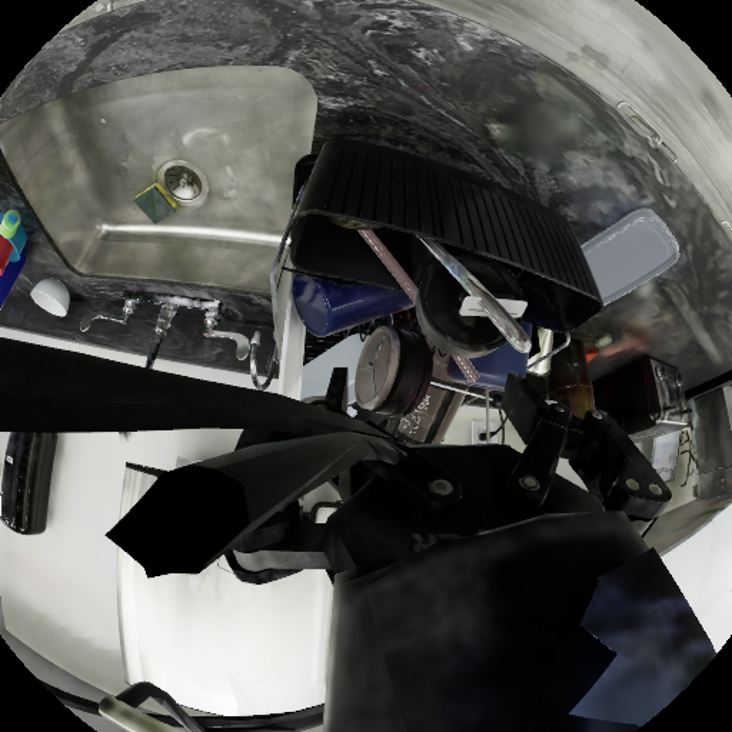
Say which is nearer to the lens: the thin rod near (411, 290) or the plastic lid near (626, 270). thin rod
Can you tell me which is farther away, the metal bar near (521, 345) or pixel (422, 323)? pixel (422, 323)
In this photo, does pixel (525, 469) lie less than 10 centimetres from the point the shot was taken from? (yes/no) Yes.
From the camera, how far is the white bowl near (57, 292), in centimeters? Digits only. 44.5
